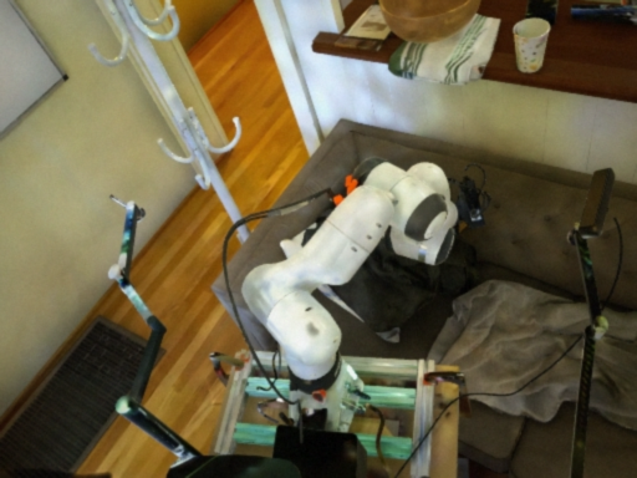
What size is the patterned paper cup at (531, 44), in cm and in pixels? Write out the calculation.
Real size ~ 12.9 cm
Endpoints: (531, 18), (531, 71)
Size in the image = 71 - 18 = 53 px
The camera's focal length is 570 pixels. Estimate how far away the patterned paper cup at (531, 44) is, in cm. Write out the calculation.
Depth = focal length * real size / size in the image = 570 * 12.9 / 53 = 138.7 cm
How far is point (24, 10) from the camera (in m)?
2.12
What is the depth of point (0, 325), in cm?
240.0
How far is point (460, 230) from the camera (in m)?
1.86
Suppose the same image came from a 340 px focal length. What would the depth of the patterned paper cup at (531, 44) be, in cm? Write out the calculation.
Depth = focal length * real size / size in the image = 340 * 12.9 / 53 = 82.8 cm
